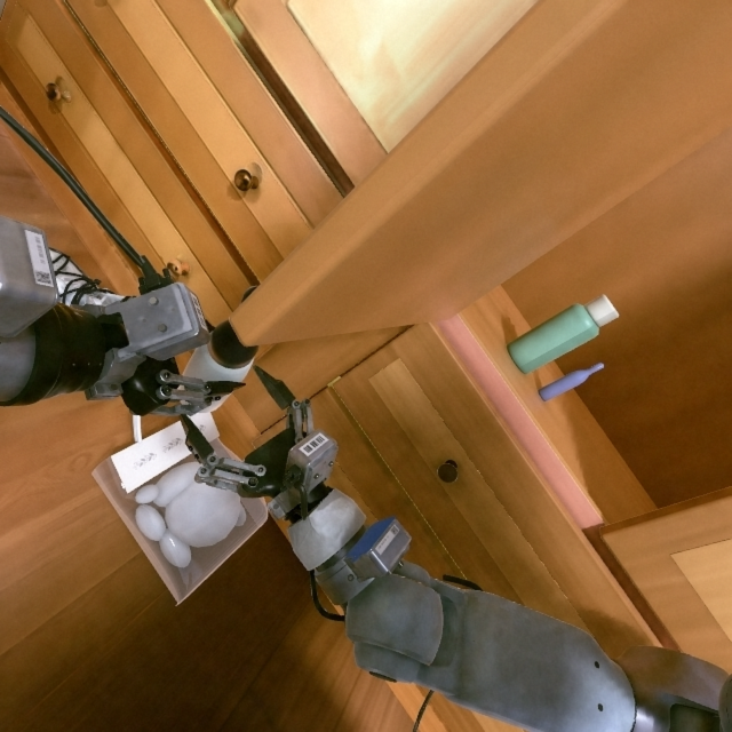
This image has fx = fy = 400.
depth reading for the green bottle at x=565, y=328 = 642 millimetres
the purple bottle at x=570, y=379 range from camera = 677 millimetres
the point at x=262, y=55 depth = 559 millimetres
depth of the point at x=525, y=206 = 258 millimetres
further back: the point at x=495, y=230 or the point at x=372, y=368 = the point at x=372, y=368
